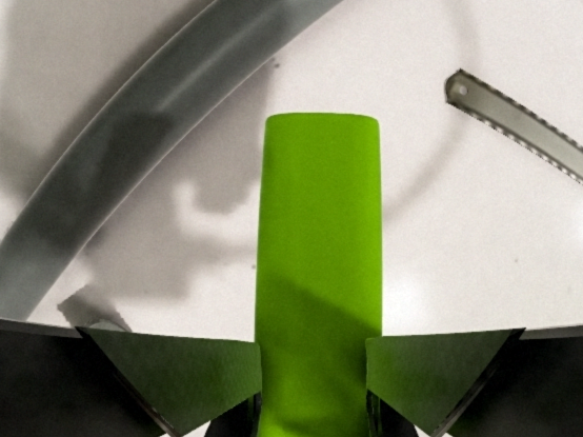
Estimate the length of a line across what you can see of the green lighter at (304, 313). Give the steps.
Actual span: about 2.3 cm
Opposite edges: (254, 313), (383, 313)
Span in the image = 383 - 254 = 129 px
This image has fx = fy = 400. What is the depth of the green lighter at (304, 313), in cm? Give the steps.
Distance from the camera = focal length * actual span / span in the image = 400 * 2.3 / 129 = 7.1 cm
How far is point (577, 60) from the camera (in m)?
0.171
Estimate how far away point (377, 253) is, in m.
0.073
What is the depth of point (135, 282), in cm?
17.1
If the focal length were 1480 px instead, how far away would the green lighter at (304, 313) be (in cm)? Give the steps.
Distance from the camera = focal length * actual span / span in the image = 1480 * 2.3 / 129 = 26.4 cm
